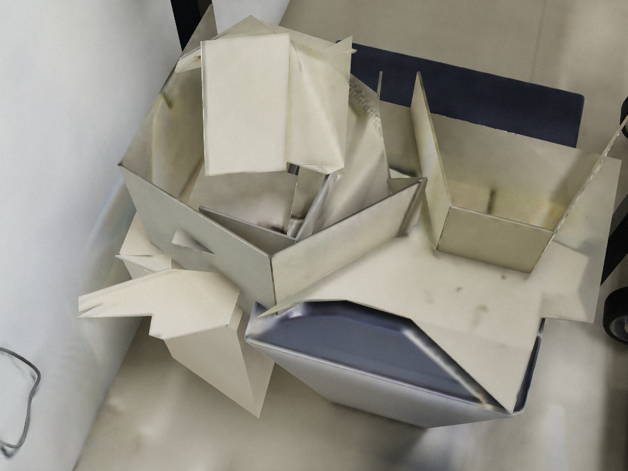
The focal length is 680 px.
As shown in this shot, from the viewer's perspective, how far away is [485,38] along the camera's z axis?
144.1 cm

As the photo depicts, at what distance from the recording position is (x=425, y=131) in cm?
70.8

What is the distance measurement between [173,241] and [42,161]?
0.176 metres

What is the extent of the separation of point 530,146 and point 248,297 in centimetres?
35.9

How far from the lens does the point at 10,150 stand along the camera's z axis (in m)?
0.661

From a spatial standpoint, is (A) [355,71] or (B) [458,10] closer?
(A) [355,71]

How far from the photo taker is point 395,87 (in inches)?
33.17

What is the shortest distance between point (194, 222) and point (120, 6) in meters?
0.322

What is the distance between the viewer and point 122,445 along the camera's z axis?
3.312 feet

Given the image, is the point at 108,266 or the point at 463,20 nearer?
the point at 108,266

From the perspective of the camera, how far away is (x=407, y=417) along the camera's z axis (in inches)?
37.05

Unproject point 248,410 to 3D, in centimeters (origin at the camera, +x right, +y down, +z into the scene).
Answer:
(-10.0, 26.7, 103.2)

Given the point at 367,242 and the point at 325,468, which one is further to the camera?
the point at 325,468

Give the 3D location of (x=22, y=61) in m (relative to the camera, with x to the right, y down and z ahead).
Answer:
(-0.276, -0.165, 0.644)

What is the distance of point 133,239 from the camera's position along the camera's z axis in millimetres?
794

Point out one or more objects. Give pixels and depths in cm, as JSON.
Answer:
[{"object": "cardboard tray", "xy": [485, 235], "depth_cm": 64.0}, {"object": "scrap cardboard", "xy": [224, 78], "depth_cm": 56.5}]

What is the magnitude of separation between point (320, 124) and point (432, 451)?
60.6 centimetres

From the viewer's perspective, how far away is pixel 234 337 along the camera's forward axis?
2.481ft
